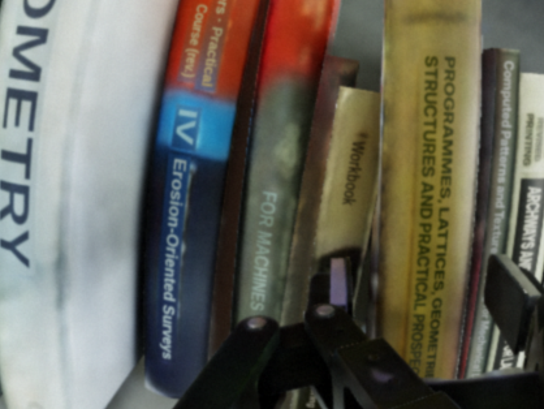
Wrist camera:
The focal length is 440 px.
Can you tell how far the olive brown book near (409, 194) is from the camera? 4.8 in
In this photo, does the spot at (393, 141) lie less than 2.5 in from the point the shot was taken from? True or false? false
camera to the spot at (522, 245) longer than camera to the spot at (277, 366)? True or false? true
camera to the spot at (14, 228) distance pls 5.2 in
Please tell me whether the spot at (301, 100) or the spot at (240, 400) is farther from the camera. the spot at (301, 100)
